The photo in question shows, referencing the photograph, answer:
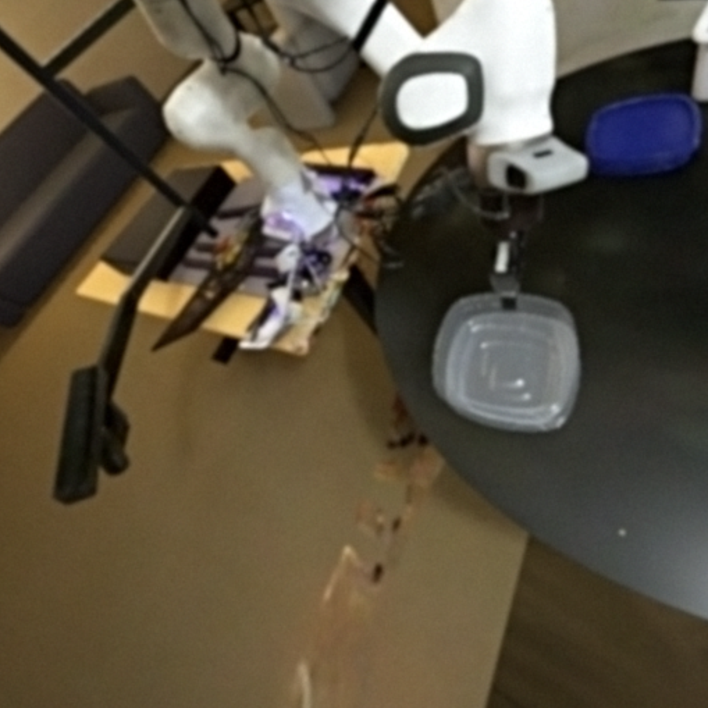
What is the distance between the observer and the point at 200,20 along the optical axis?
0.522 m

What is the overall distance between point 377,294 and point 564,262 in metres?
0.356

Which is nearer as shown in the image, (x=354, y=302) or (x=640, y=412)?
(x=640, y=412)

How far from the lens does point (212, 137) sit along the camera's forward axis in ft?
2.200

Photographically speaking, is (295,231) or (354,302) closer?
(295,231)

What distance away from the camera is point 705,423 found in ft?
1.451

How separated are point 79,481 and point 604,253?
31.27 inches

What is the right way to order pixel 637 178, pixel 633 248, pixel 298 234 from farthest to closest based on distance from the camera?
1. pixel 298 234
2. pixel 637 178
3. pixel 633 248

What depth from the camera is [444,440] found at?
0.582m

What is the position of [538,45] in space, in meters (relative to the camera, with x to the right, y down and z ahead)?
(0.171, -0.286, 0.299)

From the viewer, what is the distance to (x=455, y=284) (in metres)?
0.689

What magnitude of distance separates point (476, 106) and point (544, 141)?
0.276 ft

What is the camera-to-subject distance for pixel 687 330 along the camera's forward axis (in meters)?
0.487

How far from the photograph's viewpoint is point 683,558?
0.411 meters

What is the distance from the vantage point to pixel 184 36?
1.751 ft

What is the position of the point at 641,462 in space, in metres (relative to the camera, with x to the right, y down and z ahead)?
(0.365, 0.134, 0.458)

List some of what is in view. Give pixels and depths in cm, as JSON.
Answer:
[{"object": "blue-lidded container", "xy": [615, 134], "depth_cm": 63.7}]

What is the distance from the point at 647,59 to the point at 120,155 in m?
1.273
